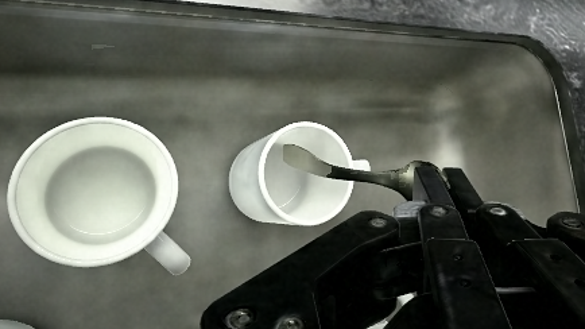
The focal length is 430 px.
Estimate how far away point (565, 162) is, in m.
0.339
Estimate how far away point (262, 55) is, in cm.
28.8
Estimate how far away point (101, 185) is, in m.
0.295
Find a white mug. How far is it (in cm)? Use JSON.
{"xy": [96, 180], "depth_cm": 29.4}
